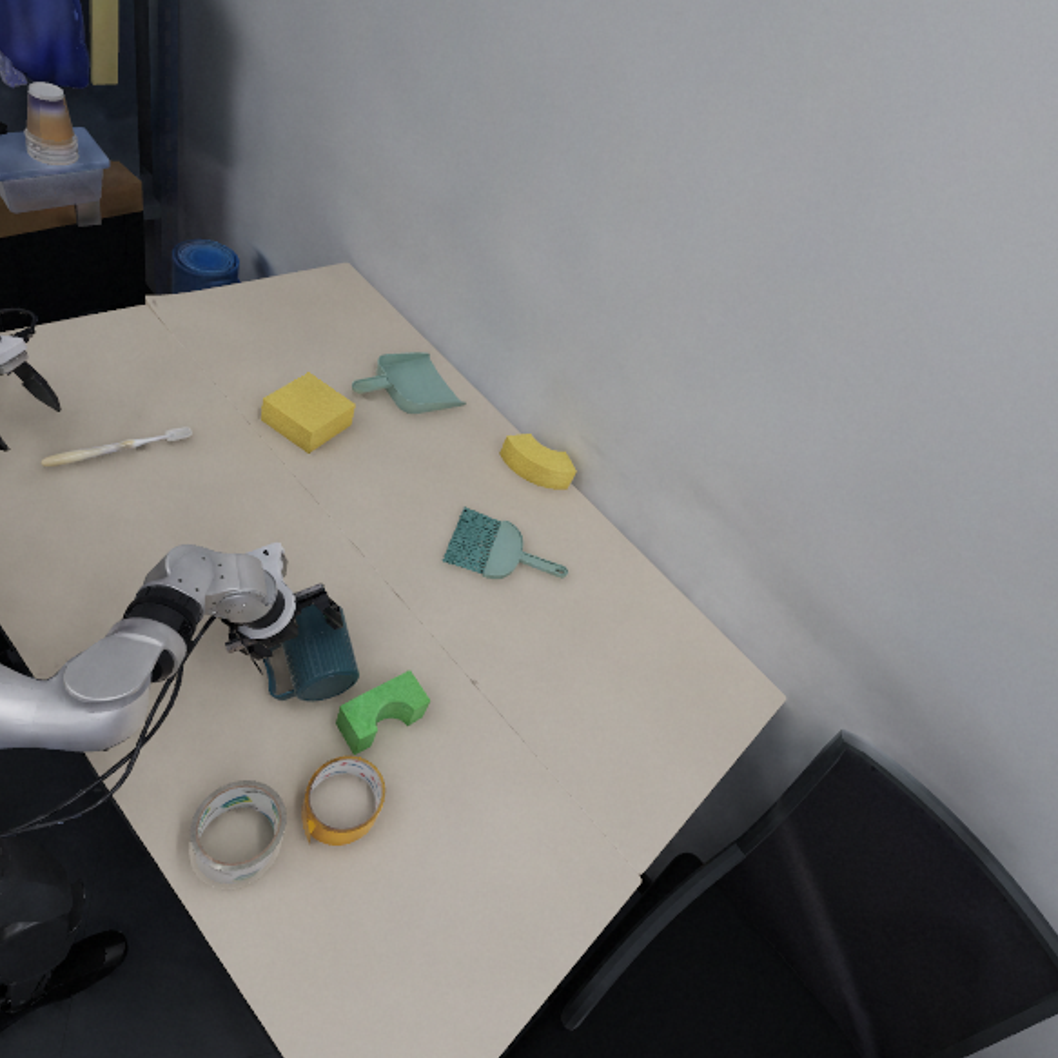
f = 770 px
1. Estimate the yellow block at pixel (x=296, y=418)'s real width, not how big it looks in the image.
about 12cm
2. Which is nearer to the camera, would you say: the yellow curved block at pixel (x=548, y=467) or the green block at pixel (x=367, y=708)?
the green block
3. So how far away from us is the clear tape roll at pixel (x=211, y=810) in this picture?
about 83cm
